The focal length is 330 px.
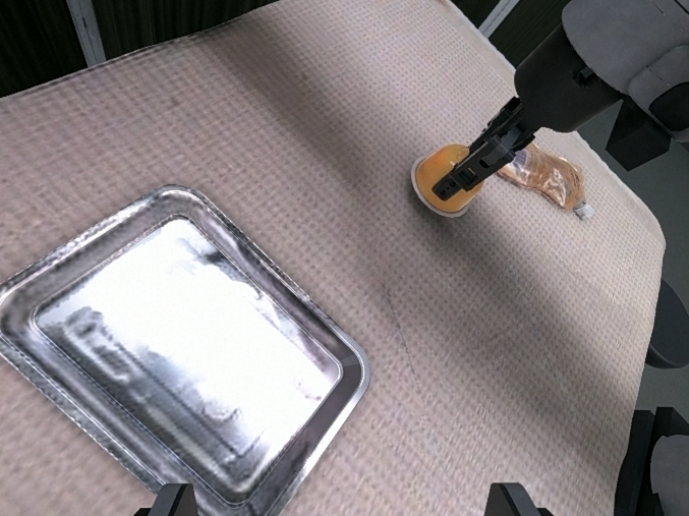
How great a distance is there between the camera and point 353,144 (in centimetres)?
41.4

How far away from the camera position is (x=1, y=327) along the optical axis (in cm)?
20.4

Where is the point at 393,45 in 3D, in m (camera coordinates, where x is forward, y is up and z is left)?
(0.522, 0.324, -0.073)

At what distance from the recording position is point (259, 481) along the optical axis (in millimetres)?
246

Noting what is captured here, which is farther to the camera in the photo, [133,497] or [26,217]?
[26,217]

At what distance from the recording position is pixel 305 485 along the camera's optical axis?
259mm

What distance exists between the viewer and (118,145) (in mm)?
296

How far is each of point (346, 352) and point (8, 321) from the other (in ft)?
0.816

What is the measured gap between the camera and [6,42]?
2.217 feet

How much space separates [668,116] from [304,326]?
1.020 ft

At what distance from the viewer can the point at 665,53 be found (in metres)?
0.222

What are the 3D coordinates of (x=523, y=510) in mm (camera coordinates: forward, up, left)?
(85, -64, -45)

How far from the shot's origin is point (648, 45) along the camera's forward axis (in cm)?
22.2

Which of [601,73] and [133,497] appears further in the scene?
[601,73]

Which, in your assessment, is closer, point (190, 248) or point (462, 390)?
point (190, 248)

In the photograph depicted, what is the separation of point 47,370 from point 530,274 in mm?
514

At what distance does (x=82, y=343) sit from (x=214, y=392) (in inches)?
4.00

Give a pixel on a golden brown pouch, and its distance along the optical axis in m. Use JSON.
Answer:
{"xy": [562, 189], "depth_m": 0.533}

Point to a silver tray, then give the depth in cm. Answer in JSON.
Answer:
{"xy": [237, 404], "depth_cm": 25.9}
